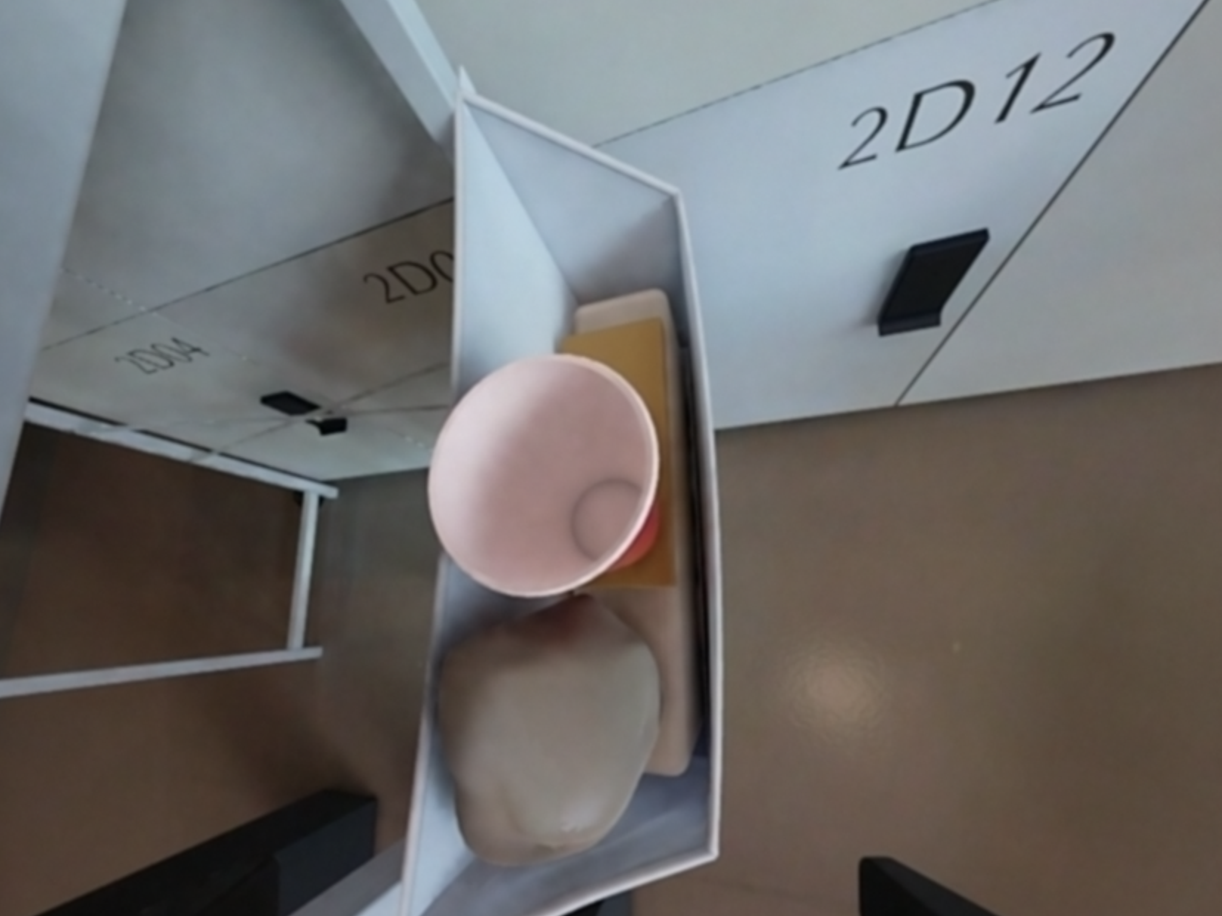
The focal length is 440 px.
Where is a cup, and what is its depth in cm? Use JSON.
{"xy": [569, 438], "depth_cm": 23.1}
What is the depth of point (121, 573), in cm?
128.6
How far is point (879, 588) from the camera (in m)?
0.643
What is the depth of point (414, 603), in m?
0.917
